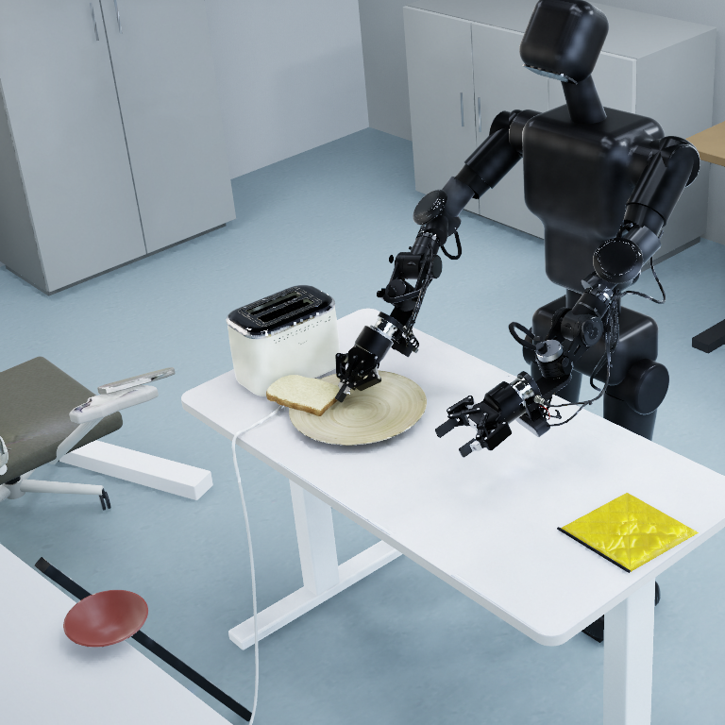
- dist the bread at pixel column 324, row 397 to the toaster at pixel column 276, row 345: 16 centimeters
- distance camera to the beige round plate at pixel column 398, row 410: 290 centimeters
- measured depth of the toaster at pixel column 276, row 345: 295 centimeters
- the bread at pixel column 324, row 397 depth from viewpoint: 293 centimeters
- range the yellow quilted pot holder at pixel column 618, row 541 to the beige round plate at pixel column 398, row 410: 64 centimeters
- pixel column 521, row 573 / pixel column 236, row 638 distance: 118 centimeters
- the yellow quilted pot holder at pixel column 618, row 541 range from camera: 245 centimeters
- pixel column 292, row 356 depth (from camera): 299 centimeters
